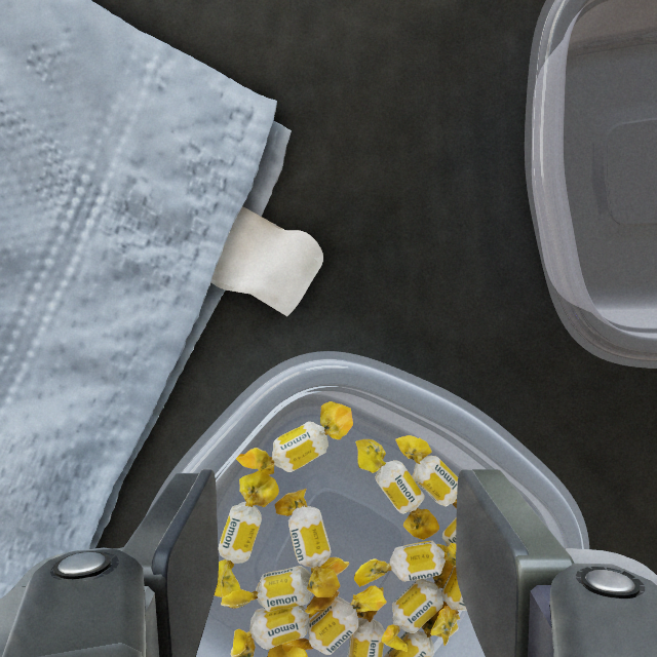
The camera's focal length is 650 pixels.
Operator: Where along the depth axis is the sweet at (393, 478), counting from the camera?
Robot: 30.0 centimeters
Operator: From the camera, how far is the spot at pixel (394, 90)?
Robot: 30.6 centimeters
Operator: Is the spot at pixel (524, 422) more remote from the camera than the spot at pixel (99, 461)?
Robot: yes
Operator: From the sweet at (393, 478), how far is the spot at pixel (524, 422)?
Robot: 7.5 centimeters
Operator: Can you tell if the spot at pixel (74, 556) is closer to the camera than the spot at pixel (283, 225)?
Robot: yes
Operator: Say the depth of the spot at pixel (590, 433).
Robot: 33.1 centimeters
